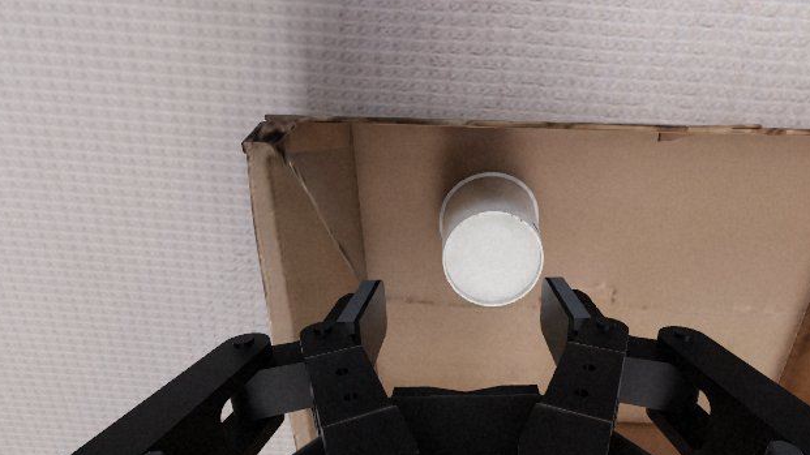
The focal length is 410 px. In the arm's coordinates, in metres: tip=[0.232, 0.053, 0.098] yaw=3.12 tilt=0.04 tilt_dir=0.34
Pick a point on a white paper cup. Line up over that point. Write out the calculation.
White paper cup: pixel (484, 218)
Going straight down, the gripper lands at: (467, 250)
Error right in the picture ≈ 0.010 m
Error up in the picture ≈ 0.017 m
Picture right, in the arm's axes = (cos(yaw), sin(yaw)) = (cos(3.12), sin(3.12)) = (-1.000, 0.022)
Picture up, in the arm's axes = (-sin(yaw), cos(yaw)) = (-0.022, -1.000)
Move = error right * picture right + error up * picture up = 0.010 * (-1.000, 0.022) + 0.017 * (-0.022, -1.000) = (-0.010, -0.017) m
Target = tip + move = (0.232, 0.053) + (-0.010, -0.017) = (0.222, 0.036) m
Distance to move = sqrt((-0.010)^2 + (-0.017)^2) = 0.01972 m
Already lined up (within 0.02 m)? 0.01972 < 0.02, so yes
